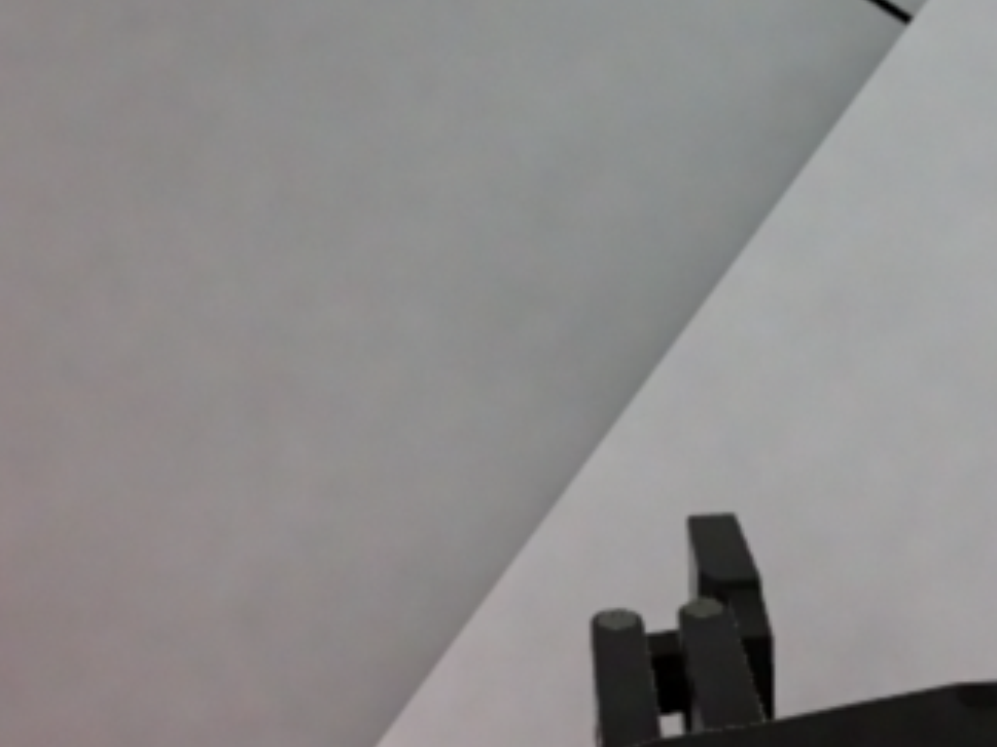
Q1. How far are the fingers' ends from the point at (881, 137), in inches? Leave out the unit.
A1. 7.7

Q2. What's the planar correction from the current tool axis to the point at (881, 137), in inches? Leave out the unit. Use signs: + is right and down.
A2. [1.4, -1.5]

